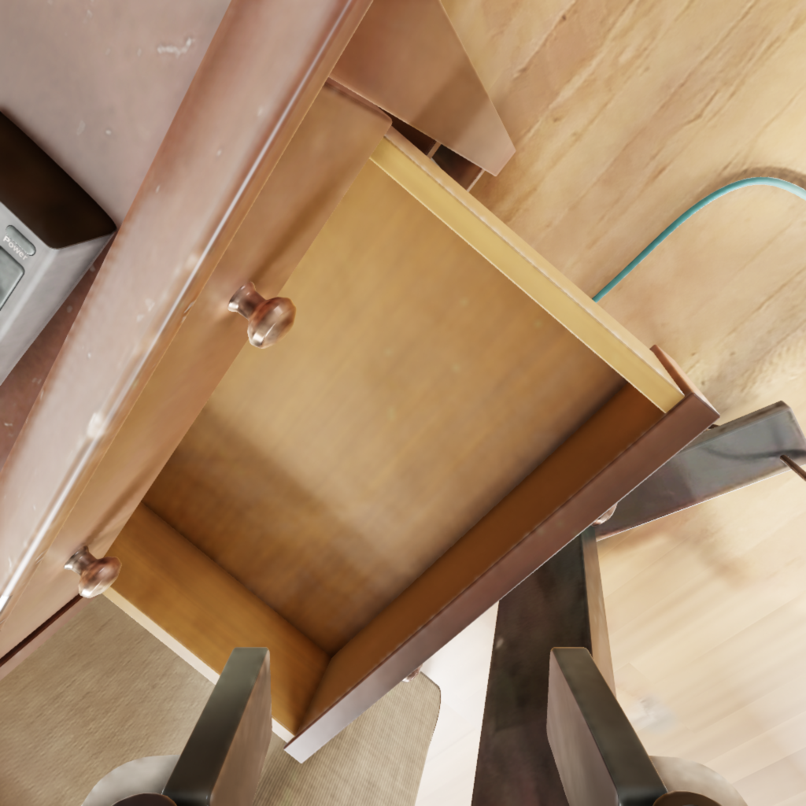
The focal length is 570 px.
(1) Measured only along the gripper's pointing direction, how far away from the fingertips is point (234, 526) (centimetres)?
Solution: 31.5
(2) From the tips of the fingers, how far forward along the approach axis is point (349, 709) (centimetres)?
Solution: 22.7
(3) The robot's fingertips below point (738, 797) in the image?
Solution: no
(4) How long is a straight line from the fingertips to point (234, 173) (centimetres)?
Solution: 11.1
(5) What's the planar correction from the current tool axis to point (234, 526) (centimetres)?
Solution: 13.5 to the left; 9.4 down
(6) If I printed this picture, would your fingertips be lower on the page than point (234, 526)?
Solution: yes
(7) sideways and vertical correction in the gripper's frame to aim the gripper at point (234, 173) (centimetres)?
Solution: 3.5 to the left; 10.5 up
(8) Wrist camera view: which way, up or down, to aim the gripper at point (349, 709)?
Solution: down
